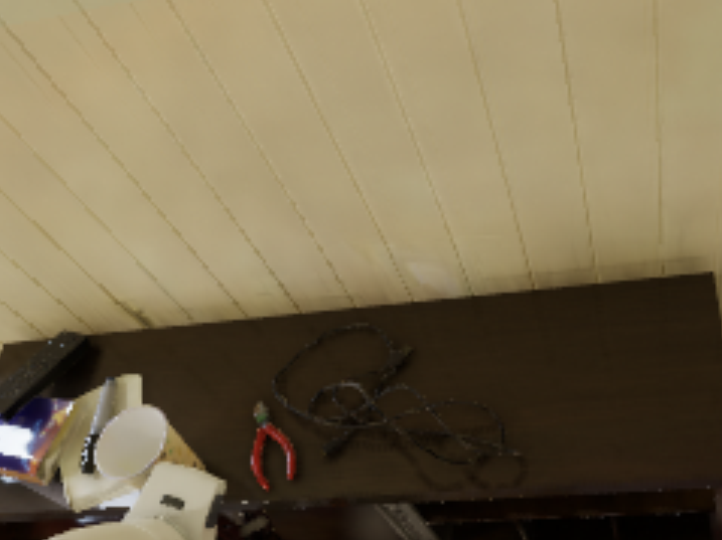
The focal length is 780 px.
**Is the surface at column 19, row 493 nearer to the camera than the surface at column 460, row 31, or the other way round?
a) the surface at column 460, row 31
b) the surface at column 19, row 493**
a

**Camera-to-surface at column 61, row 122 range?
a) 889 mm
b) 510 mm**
a

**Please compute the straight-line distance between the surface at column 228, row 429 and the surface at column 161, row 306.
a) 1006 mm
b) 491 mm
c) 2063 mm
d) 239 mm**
d

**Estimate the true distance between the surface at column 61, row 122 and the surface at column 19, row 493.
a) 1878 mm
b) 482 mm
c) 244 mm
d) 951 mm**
b

